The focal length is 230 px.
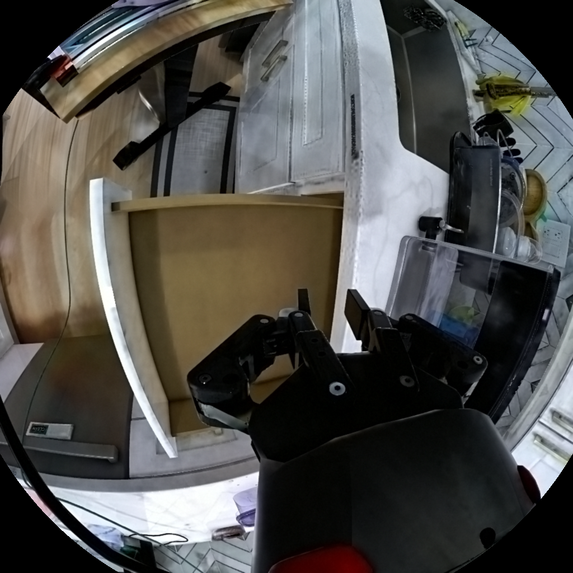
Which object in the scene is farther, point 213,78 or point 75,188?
point 213,78

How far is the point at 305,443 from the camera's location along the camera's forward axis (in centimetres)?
5.4

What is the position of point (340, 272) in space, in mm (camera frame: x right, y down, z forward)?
(83, -22, 342)

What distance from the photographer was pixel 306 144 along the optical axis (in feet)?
1.297

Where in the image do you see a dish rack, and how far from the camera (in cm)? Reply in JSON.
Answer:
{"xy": [466, 159], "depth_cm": 37.8}

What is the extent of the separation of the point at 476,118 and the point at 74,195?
63.93 inches

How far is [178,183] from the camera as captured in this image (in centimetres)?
91.8

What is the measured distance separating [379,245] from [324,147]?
201mm

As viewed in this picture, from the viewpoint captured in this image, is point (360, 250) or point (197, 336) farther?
point (197, 336)

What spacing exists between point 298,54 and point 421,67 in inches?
20.52

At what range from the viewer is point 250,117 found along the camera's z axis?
689 mm

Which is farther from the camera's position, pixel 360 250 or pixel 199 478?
pixel 199 478

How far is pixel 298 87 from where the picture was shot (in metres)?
0.379

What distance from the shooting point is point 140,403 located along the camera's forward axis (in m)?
0.289

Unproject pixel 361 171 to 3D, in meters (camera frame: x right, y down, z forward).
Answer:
(0.102, -0.155, 0.270)

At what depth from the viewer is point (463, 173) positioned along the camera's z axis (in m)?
0.380

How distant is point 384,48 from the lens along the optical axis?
214 millimetres

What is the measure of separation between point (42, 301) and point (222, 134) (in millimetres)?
1311
